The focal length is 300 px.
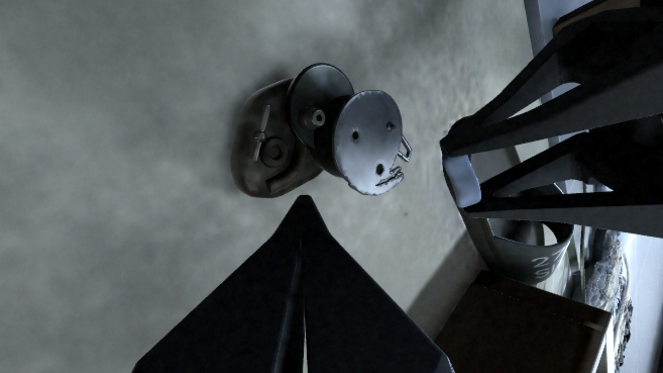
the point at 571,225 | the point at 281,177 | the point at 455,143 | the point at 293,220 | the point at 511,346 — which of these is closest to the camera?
the point at 293,220

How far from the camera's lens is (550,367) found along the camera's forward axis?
0.256 m

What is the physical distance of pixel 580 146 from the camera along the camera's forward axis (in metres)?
0.152

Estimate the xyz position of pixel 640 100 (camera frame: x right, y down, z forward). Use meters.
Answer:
(0.093, -0.026, 0.095)

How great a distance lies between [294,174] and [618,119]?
12.4 cm

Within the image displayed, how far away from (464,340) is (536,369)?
56 millimetres

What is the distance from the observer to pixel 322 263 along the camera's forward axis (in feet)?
0.208

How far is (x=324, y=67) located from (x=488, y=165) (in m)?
0.218

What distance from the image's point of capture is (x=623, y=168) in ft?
0.427

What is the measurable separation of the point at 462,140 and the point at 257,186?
0.312ft

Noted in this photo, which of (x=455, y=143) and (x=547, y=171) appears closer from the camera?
(x=455, y=143)

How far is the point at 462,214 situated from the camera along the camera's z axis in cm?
30.7

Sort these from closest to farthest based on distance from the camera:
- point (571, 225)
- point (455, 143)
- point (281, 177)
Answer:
point (455, 143) < point (281, 177) < point (571, 225)

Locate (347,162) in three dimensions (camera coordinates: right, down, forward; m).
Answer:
(0.007, -0.012, 0.146)

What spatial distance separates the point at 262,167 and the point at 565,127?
0.121m

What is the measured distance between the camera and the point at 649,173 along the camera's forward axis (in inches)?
4.85

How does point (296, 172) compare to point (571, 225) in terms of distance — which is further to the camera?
point (571, 225)

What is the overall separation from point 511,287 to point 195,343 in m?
0.359

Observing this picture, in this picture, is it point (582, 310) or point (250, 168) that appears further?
point (582, 310)

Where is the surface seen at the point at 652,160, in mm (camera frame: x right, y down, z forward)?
(130, -11, 128)

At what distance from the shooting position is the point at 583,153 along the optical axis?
0.482 ft

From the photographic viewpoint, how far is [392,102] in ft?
0.527

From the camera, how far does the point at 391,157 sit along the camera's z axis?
16.7 cm
